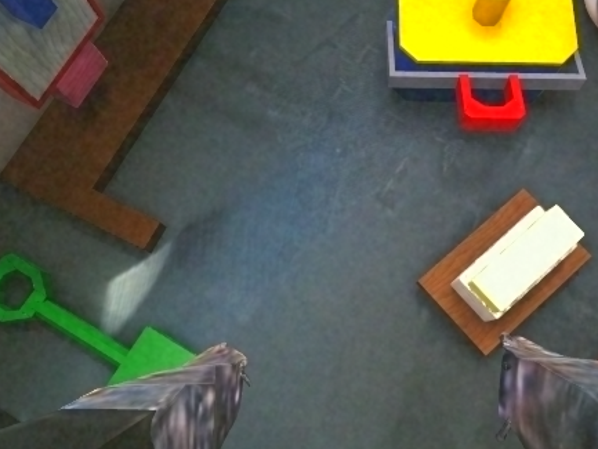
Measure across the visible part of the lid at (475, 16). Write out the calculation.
True size ~ 12.2 cm
Edge pixels: (399, 15), (574, 18)
Size in the image = sqrt((574 - 399)**2 + (18 - 15)**2) = 175 px
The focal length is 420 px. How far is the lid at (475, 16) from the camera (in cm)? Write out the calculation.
Depth = focal length * true size / size in the image = 420 * 12.2 / 175 = 29.3 cm
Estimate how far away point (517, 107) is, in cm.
27.2
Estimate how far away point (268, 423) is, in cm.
27.5
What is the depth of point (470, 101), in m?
0.27
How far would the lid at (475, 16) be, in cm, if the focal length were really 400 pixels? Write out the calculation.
Depth = focal length * true size / size in the image = 400 * 12.2 / 175 = 27.9 cm
